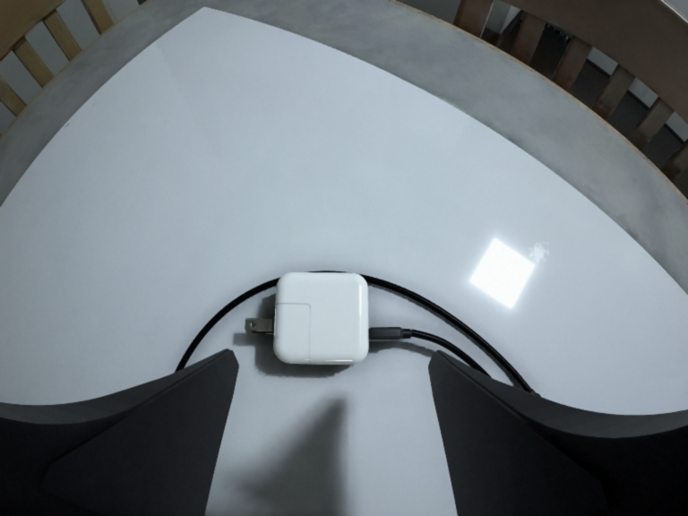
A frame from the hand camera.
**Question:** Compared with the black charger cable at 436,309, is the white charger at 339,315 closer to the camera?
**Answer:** Yes

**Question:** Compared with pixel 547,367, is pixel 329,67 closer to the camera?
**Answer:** No

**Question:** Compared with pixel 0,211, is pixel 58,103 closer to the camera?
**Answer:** No

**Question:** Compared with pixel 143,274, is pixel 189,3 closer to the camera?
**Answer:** No

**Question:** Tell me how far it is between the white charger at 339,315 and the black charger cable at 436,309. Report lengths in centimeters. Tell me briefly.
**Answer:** My estimate is 6.0 centimeters.

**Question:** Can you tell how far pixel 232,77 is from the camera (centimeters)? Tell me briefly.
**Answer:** Somewhere near 24.6 centimeters.

